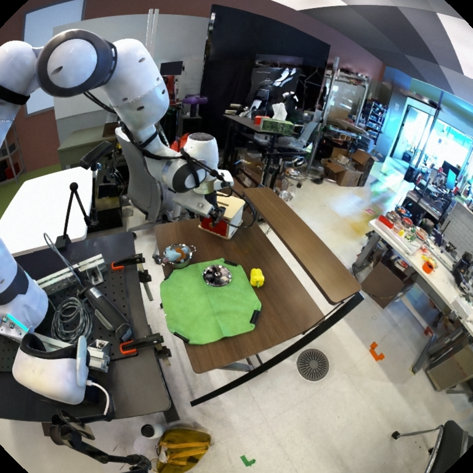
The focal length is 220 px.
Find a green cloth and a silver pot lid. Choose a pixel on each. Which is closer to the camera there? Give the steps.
Green cloth: at (229, 316), depth ≈ 61.8 cm
Silver pot lid: at (209, 273), depth ≈ 72.7 cm
Depths: 61.8 < 72.7
Answer: green cloth
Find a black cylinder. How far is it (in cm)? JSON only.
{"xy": [93, 295], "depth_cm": 45.1}
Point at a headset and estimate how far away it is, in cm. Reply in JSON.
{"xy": [66, 379], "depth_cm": 22.6}
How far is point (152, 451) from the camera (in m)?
0.646
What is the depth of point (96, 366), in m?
0.334
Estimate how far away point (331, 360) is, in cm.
117.0
